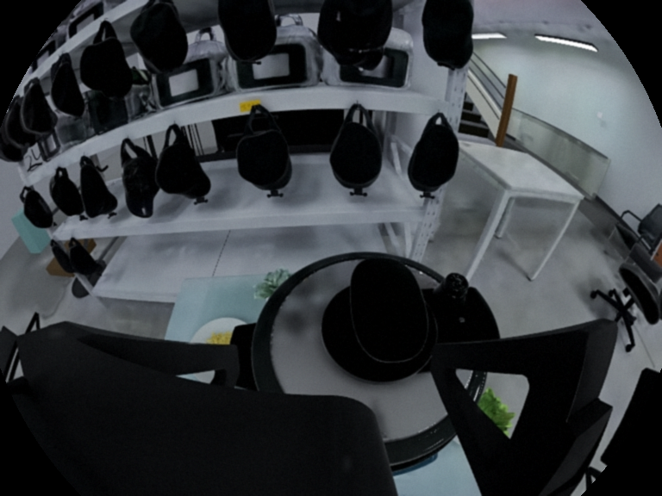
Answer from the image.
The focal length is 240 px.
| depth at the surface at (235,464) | 13 mm |
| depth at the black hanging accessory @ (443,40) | 386 mm |
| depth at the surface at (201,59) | 560 mm |
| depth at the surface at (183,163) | 551 mm |
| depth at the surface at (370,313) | 168 mm |
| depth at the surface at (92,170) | 525 mm |
